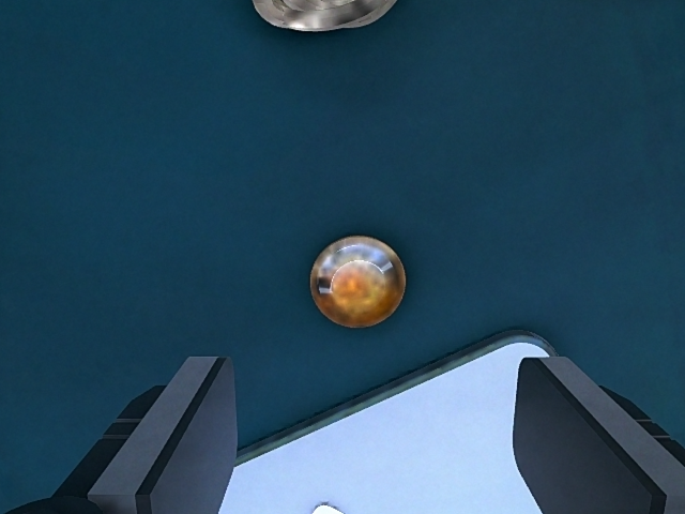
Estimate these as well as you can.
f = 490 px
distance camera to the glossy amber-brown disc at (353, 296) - 15.2 centimetres
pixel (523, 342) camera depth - 15.9 centimetres
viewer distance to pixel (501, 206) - 15.5 centimetres
